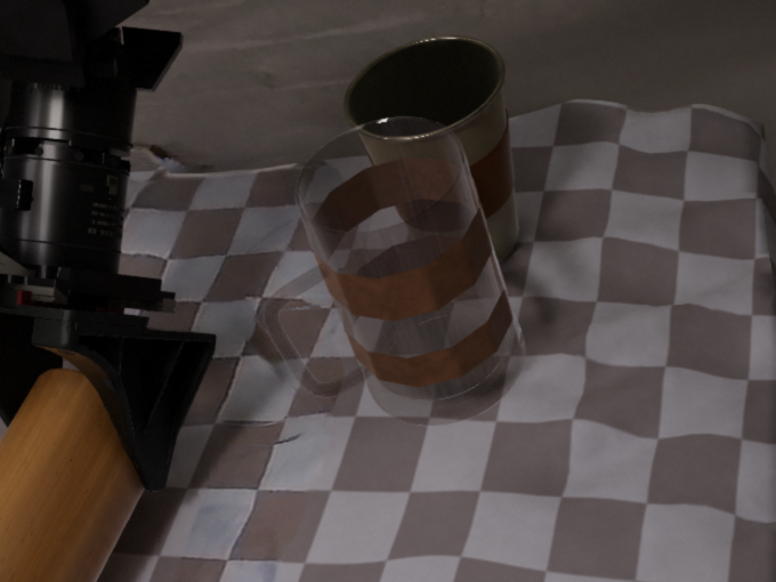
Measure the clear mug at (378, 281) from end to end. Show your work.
Real size ≈ 14.5 cm
Edges: (333, 138), (424, 425)
Apparent size = √((424 − 333)² + (425 − 138)²) = 301 px
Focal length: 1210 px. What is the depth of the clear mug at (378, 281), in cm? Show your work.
Distance = focal length × real size ÷ apparent size = 1210 × 14.5 ÷ 301 = 58.3 cm
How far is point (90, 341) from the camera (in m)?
0.53
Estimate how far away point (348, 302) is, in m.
0.54
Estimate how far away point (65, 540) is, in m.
0.54
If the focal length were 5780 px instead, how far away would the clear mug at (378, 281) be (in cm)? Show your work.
Distance = focal length × real size ÷ apparent size = 5780 × 14.5 ÷ 301 = 278.4 cm
